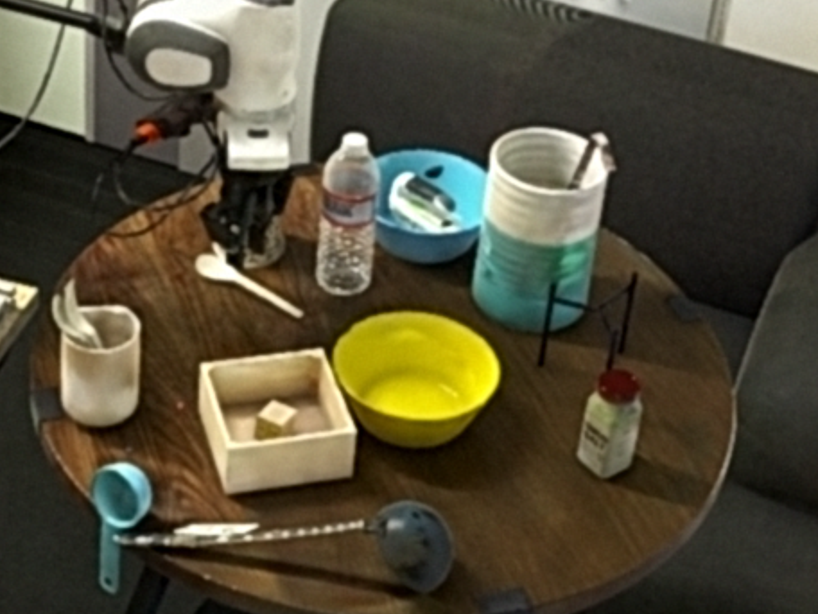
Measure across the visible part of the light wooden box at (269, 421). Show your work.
Actual size ≈ 15.1 cm
Edges: (204, 430), (347, 411)
Size in pixels = √((347 - 204)² + (430 - 411)²) = 144 px
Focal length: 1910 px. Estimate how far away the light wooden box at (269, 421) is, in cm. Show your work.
Distance = focal length · actual size / size in pixels = 1910 · 15.1 / 144 = 200.3 cm
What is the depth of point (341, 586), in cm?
181.3
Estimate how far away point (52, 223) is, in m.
4.032
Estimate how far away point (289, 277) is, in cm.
221.8
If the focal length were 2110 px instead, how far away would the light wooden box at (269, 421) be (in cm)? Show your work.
Distance = focal length · actual size / size in pixels = 2110 · 15.1 / 144 = 221.3 cm
